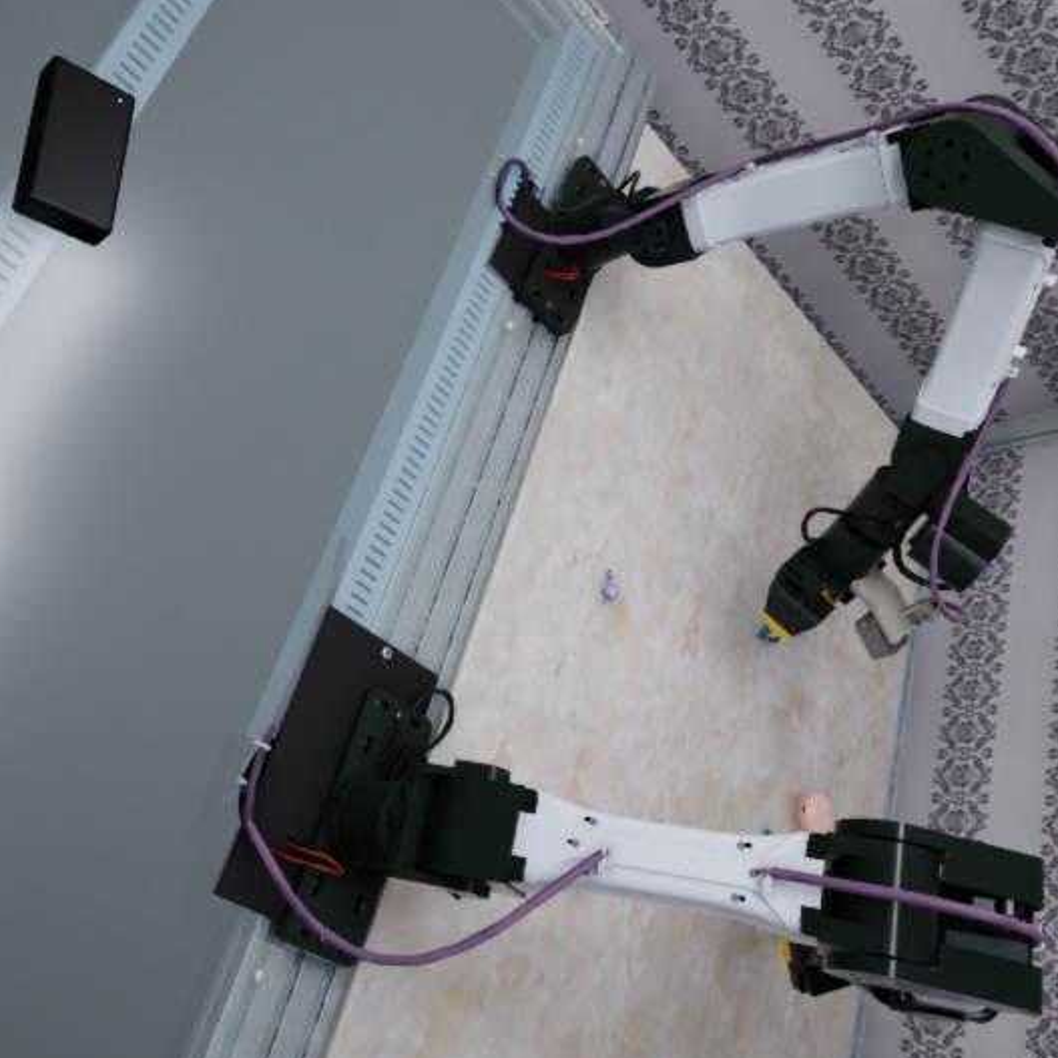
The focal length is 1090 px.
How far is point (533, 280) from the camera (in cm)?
104.1
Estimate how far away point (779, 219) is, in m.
0.93
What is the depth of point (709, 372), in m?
1.25
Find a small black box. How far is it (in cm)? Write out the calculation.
Pixel: (71, 135)
Opposite edges: (59, 230), (92, 73)
Apparent size = √((92 - 59)² + (230 - 73)²) = 160 px
Actual size ≈ 11.2 cm
Distance = focal length × actual size / apparent size = 1090 × 11.2 / 160 = 76.3 cm
